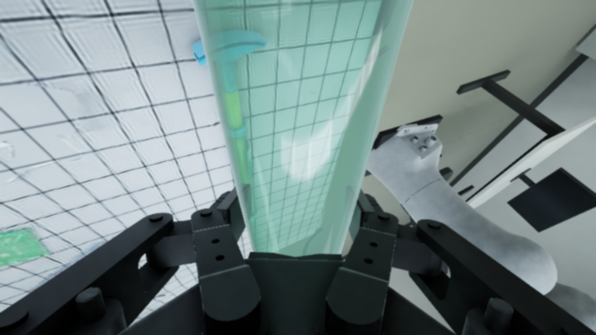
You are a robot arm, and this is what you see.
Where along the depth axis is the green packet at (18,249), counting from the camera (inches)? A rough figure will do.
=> 14 inches.
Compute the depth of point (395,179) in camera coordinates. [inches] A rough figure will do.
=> 23 inches.
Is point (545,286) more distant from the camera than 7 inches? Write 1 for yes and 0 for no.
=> 1
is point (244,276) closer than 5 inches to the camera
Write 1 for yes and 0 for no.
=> 1
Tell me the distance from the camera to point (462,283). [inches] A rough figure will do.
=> 3 inches.
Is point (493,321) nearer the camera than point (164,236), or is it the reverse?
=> Point (493,321).
